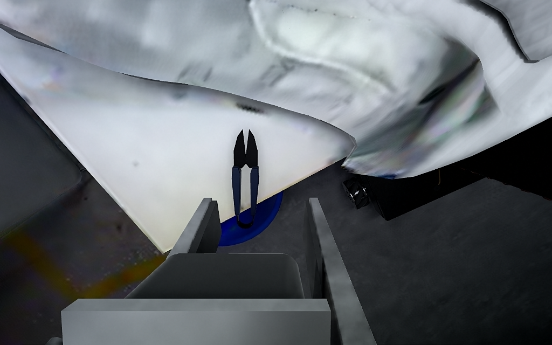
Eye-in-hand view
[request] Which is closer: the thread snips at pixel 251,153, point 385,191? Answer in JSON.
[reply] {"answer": "thread snips at pixel 251,153"}
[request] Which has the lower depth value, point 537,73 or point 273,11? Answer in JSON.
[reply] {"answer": "point 273,11"}
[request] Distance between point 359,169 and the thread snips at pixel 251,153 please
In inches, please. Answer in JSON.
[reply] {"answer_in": 4.4}
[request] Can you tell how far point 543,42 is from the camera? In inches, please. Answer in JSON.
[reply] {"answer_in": 7.5}
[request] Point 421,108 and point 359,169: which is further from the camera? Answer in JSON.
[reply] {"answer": "point 359,169"}
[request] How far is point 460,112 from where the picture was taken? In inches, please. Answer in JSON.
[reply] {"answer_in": 7.8}
